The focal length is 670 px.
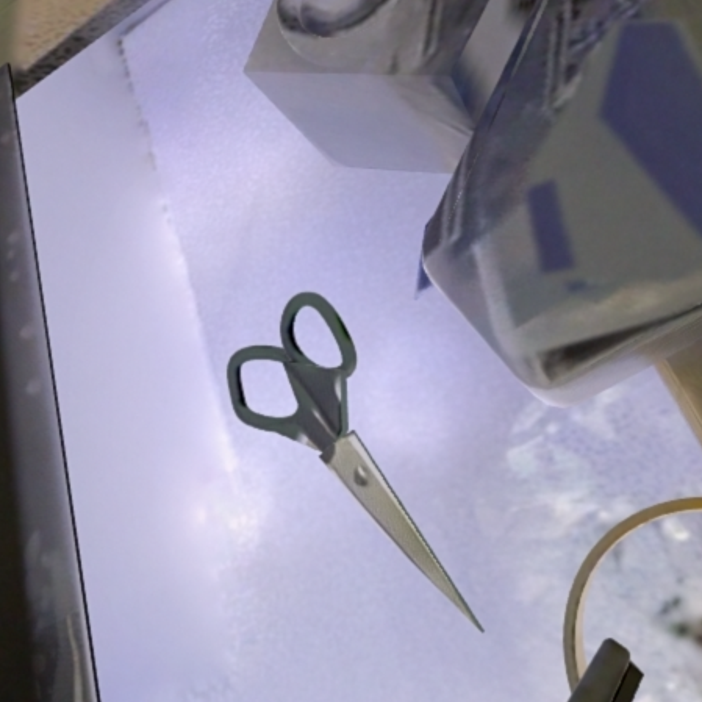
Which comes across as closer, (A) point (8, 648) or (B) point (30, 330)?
(A) point (8, 648)

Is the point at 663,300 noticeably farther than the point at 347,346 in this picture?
No

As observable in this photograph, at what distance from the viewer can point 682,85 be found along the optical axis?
194 millimetres

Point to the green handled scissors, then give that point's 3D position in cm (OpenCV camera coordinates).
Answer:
(321,421), at (-1.2, 2.5, 25.9)

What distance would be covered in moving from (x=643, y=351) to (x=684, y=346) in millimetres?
30

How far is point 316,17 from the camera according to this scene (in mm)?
216

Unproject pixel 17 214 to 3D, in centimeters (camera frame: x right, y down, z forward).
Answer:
(-19.1, -7.9, 36.9)

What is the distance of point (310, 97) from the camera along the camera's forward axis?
0.23 meters

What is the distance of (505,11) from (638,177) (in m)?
0.07

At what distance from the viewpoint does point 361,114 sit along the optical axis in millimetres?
235

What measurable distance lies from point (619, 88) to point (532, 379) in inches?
3.68

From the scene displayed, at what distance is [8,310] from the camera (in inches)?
13.98

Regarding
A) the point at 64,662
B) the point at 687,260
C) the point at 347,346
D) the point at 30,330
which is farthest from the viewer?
the point at 30,330

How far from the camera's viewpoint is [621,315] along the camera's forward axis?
0.624ft

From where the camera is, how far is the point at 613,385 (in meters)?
0.23

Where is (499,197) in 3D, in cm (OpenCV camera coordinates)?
(4.7, -5.0, 21.0)

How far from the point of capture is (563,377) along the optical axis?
19.5cm

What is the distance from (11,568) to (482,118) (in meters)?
0.28
